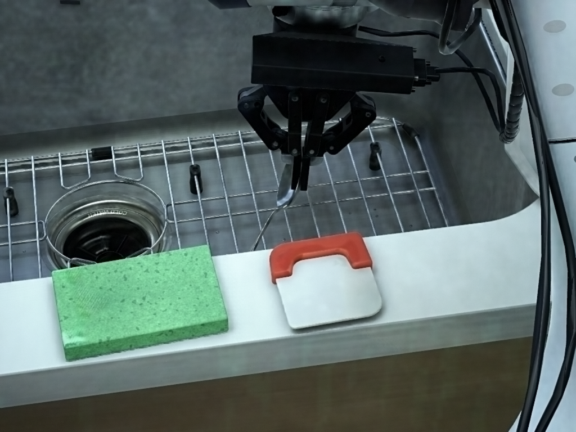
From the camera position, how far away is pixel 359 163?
1537mm

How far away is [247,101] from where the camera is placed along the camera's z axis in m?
1.320

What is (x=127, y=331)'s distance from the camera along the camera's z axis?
1.036 meters

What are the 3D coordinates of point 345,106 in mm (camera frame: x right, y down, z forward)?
(61, -117, 1567)

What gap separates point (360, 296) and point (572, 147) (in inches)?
16.09

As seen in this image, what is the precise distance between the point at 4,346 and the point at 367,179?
0.537 m

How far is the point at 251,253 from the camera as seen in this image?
111.2 cm

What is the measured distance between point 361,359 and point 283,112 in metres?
0.300

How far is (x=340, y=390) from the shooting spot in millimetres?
1138

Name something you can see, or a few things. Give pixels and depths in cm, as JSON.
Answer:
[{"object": "sink grid", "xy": [197, 185], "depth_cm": 147.8}, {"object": "silver spoon", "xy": [283, 189], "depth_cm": 139.8}, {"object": "green sponge", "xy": [116, 298], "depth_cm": 105.9}]

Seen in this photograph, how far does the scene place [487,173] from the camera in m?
1.357

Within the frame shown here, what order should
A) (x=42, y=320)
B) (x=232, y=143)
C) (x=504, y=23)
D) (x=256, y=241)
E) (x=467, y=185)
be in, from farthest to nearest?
(x=232, y=143)
(x=467, y=185)
(x=256, y=241)
(x=42, y=320)
(x=504, y=23)

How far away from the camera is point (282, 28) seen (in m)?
1.271

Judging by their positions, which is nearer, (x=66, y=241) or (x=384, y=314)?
(x=384, y=314)

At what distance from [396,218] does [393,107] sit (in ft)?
0.488

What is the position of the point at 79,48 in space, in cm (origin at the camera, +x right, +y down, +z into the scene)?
(-20.9, -16.7, 146.7)

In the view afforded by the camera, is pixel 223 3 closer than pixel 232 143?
Yes

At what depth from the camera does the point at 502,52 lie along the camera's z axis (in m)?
1.292
